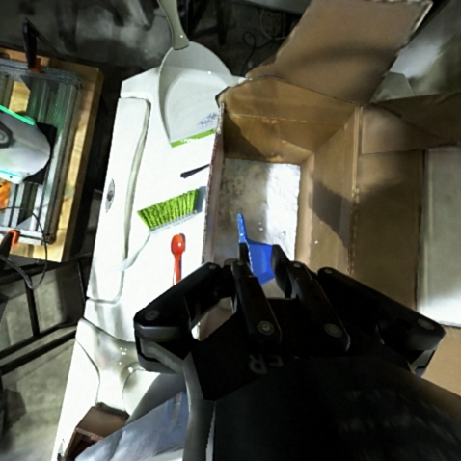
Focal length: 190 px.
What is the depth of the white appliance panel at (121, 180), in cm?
49.9
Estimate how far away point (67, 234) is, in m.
0.585
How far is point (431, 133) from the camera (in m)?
0.176
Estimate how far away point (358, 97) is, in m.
0.188
